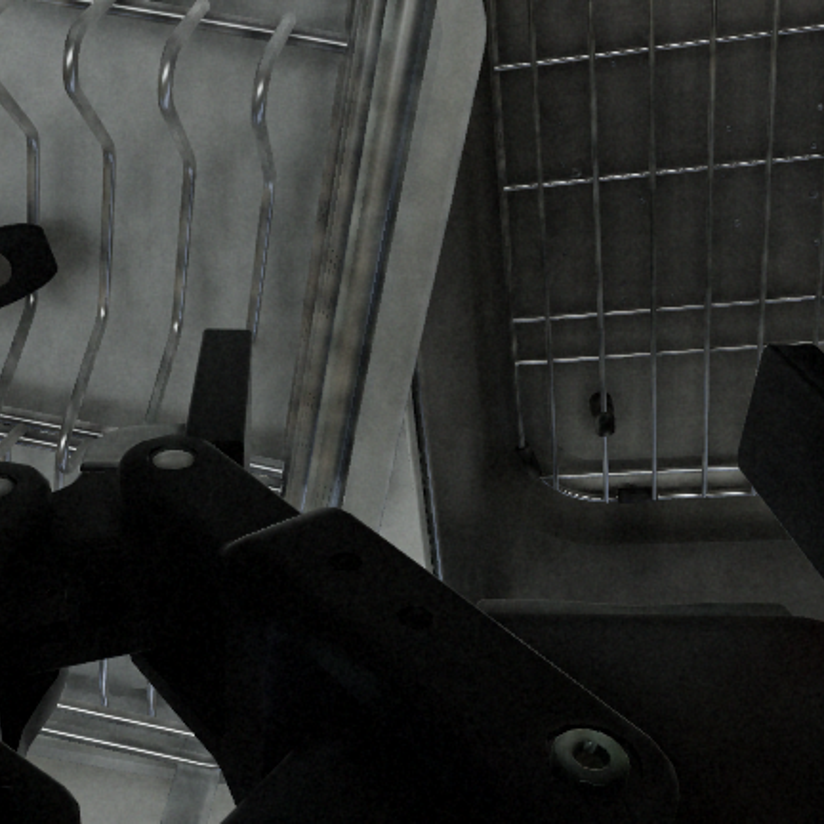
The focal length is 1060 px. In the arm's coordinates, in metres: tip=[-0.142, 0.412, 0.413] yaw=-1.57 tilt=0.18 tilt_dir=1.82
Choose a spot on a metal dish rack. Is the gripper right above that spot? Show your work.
Metal dish rack: pixel (329, 376)
Where the gripper would land: (493, 1)
Offset right in the image ≈ -0.030 m
Offset up in the image ≈ -0.024 m
Image right, in the arm's axes = (cos(yaw), sin(yaw)) = (cos(-1.57), sin(-1.57)) = (0.001, -1.000)
Image up, in the arm's axes = (-sin(yaw), cos(yaw)) = (1.000, 0.001)
Move = offset right · image right + offset up · image up = -0.030 · (0.001, -1.000) + (-0.024) · (1.000, 0.001) = (-0.024, 0.030) m
Goal = tip + move = (-0.142, 0.412) + (-0.024, 0.030) = (-0.166, 0.442) m
Length of the move = √((-0.024)² + 0.030²) = 0.038 m
Lined up (within 0.02 m)? 0.038 ≥ 0.02, so no
